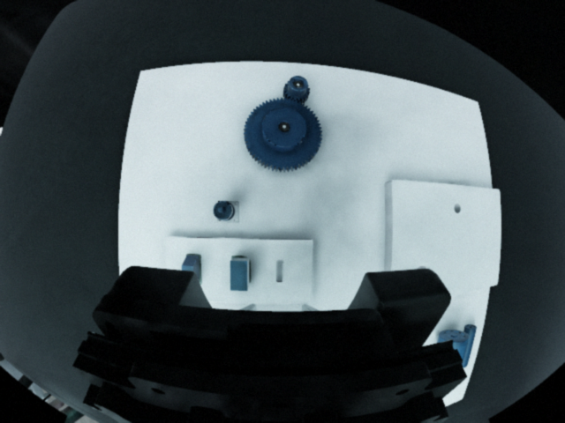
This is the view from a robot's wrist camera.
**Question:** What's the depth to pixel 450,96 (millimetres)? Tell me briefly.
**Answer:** Roughly 214 millimeters from the viewpoint.

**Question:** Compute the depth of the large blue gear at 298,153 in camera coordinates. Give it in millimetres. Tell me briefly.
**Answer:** Estimated at 187 millimeters.

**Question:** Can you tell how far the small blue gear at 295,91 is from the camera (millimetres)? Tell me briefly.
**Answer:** About 181 millimeters from the camera.

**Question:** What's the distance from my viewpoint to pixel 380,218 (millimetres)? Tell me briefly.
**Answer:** 200 millimeters from the camera.

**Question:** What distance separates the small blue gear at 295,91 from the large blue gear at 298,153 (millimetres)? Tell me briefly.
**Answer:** roughly 51 millimeters

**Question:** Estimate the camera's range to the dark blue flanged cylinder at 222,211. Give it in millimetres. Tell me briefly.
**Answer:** Estimated at 158 millimeters.

